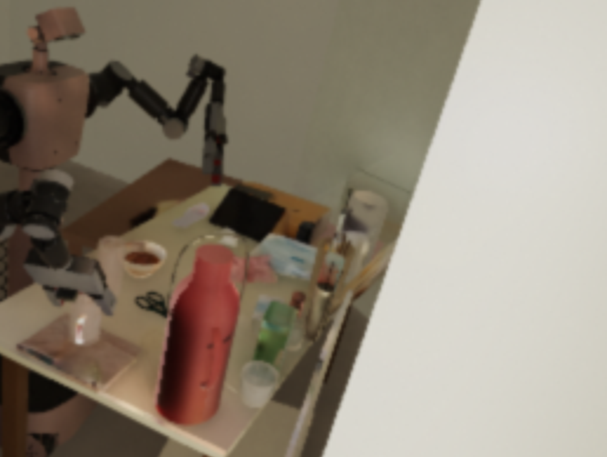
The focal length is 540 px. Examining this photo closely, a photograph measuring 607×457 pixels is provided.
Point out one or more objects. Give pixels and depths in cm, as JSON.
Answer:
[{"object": "flat pinkish-beige rectangle", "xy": [55, 345], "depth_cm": 137.4}, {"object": "small translucent cup", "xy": [257, 392], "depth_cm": 131.4}, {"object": "large red thermos", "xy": [201, 347], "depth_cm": 116.0}]

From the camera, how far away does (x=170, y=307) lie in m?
1.168

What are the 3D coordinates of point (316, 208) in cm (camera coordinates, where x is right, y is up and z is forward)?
(5.1, 8.6, 225.1)

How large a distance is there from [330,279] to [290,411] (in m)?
0.489

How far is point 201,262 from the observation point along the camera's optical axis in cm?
111.5

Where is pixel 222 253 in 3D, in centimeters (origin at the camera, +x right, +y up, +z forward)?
(-17.4, -5.1, 114.9)

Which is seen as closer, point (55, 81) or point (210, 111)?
point (55, 81)

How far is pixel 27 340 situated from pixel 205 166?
2.536 feet

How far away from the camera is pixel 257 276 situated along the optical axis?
186.6cm

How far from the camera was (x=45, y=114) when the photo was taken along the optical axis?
1.491 m

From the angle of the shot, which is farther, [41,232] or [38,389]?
[38,389]

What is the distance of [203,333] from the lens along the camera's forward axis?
1144 mm

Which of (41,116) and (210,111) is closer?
(41,116)

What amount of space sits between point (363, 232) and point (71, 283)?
3.300ft

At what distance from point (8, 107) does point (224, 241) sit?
853 mm

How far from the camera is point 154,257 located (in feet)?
5.814

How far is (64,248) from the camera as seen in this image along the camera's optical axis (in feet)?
3.530

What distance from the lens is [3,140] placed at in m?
1.439
